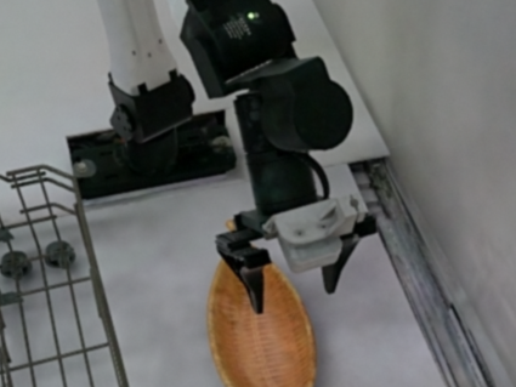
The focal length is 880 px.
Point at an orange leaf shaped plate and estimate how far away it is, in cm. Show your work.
Position in the image: (264, 343)
Edge pixels: (213, 359), (316, 359)
Span in pixels = 316 - 213 = 103 px
Actual span ≈ 10.5 cm
Depth = focal length × actual span / span in pixels = 880 × 10.5 / 103 = 89.7 cm
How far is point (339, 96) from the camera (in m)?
0.702
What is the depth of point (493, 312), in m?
0.935
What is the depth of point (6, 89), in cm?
119.0
